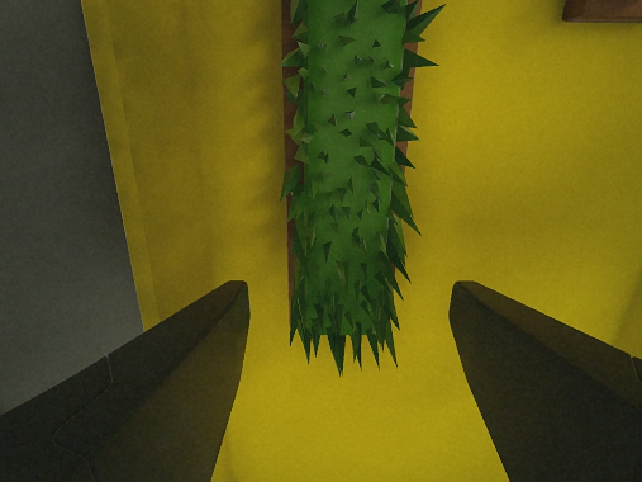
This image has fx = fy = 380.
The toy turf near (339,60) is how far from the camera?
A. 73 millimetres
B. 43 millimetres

A

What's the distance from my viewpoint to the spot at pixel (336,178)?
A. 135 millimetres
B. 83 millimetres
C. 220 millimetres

B

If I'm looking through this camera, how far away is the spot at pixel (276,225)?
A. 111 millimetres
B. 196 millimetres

A

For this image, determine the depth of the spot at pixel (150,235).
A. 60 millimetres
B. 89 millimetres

B

